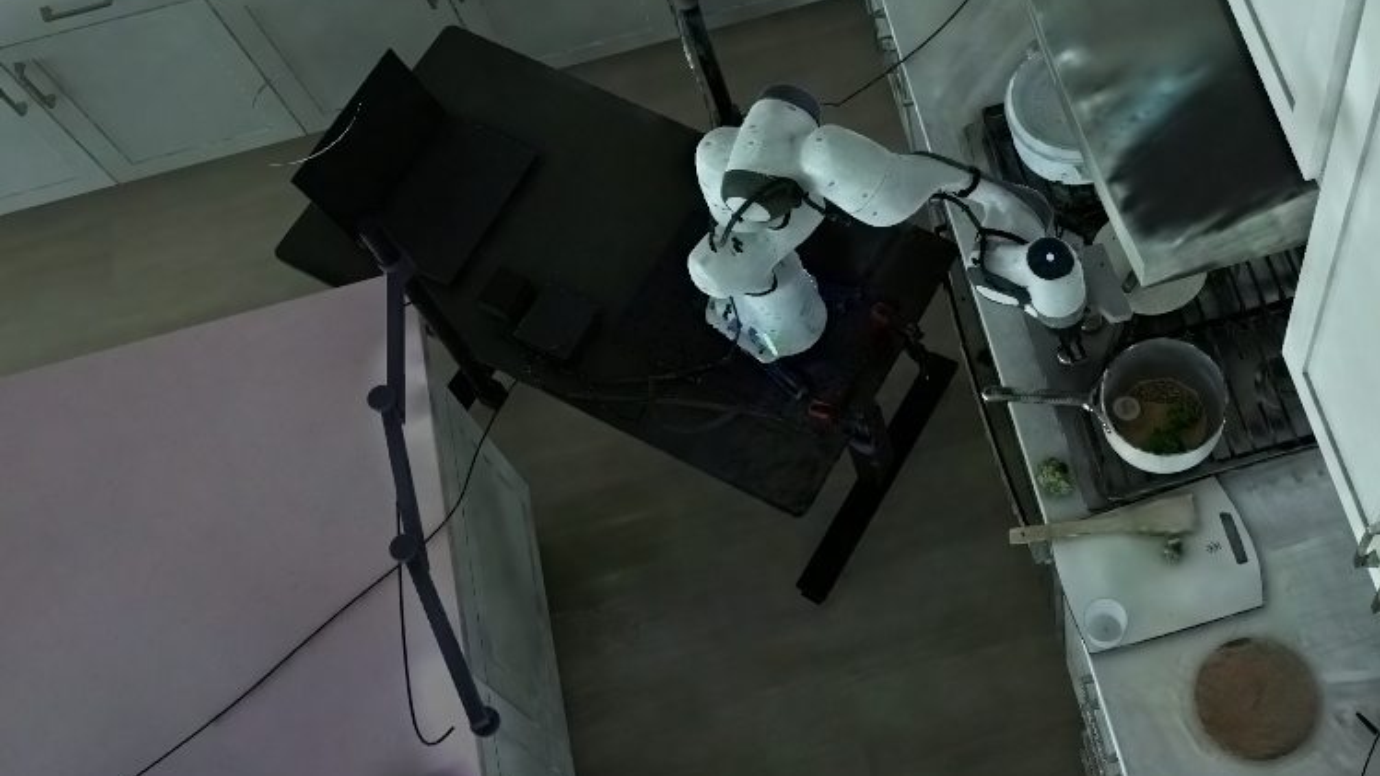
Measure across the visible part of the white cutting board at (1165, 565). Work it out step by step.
Physical size: about 31.2 cm
Edge pixels: (1065, 598), (1250, 537)
Size in pixels = sqrt((1250 - 1065)^2 + (598 - 537)^2) = 195 px
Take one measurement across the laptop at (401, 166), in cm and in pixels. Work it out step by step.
Physical size: about 35.2 cm
Edge pixels: (335, 119), (491, 229)
Size in pixels = sqrt((491 - 335)^2 + (229 - 119)^2) = 191 px
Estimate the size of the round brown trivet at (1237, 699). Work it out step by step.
Physical size: about 18.7 cm
Edge pixels: (1193, 699), (1317, 699)
Size in pixels = 1317 - 1193 = 124 px
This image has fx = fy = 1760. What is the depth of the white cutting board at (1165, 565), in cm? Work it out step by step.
Distance = focal length * physical size / size in pixels = 1760 * 31.2 / 195 = 281.6 cm
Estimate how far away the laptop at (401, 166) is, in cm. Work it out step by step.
Distance = focal length * physical size / size in pixels = 1760 * 35.2 / 191 = 324.4 cm
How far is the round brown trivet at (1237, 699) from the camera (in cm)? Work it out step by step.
Distance = focal length * physical size / size in pixels = 1760 * 18.7 / 124 = 265.4 cm
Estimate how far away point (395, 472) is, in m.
2.592
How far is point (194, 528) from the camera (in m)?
2.955
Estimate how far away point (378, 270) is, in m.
3.400
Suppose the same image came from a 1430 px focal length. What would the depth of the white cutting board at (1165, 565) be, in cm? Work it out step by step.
Distance = focal length * physical size / size in pixels = 1430 * 31.2 / 195 = 228.8 cm
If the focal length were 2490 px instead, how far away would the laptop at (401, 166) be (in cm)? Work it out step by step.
Distance = focal length * physical size / size in pixels = 2490 * 35.2 / 191 = 458.9 cm
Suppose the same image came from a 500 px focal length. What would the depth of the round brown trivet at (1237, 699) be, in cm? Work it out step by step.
Distance = focal length * physical size / size in pixels = 500 * 18.7 / 124 = 75.4 cm
